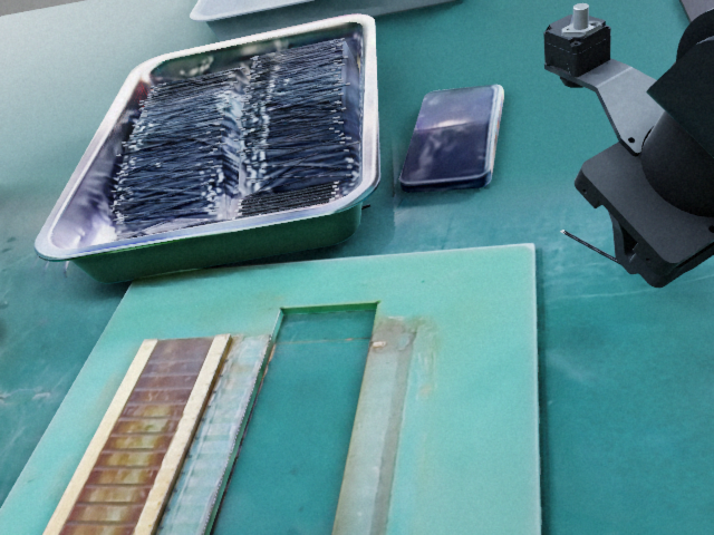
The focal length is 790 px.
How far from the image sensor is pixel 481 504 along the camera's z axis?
38.0 cm

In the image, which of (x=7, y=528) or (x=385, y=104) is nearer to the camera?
(x=7, y=528)

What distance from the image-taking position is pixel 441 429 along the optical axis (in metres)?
0.422

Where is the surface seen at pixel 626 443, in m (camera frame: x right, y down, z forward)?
(0.135, 0.088, 0.396)

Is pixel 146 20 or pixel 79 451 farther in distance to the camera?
pixel 146 20

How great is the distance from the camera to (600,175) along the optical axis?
37.7 centimetres

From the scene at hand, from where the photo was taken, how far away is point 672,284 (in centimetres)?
47.8

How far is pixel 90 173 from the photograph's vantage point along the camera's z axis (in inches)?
26.56

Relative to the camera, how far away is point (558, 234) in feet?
1.771

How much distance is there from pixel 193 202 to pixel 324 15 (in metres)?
0.378

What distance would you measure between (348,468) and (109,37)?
884 mm

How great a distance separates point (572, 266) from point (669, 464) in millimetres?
161

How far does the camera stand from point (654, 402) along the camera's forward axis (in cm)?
41.2

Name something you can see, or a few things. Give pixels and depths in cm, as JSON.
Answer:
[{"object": "green jig", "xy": [449, 414], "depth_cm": 42.9}, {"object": "dark phone", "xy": [443, 127], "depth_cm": 67.1}]

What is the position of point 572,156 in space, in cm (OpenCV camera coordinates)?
(16.7, -8.6, 61.2)

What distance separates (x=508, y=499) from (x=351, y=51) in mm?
567

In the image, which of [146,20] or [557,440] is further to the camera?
[146,20]

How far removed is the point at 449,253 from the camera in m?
0.540
